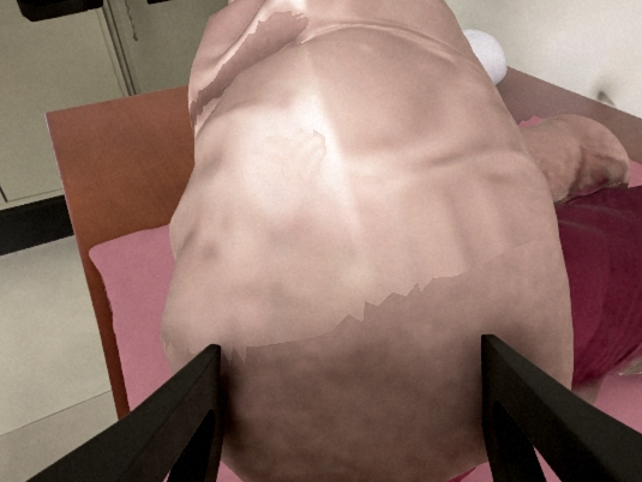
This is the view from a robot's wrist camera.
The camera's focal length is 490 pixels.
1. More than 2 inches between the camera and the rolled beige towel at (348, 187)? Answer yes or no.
Yes.
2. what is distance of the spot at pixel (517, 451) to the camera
3.7 inches.
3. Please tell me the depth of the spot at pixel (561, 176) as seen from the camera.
15.6 inches.
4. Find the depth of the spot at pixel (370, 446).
4.2 inches.
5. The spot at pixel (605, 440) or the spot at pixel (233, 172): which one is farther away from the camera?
The spot at pixel (233, 172).
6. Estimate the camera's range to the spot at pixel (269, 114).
5.0 inches.
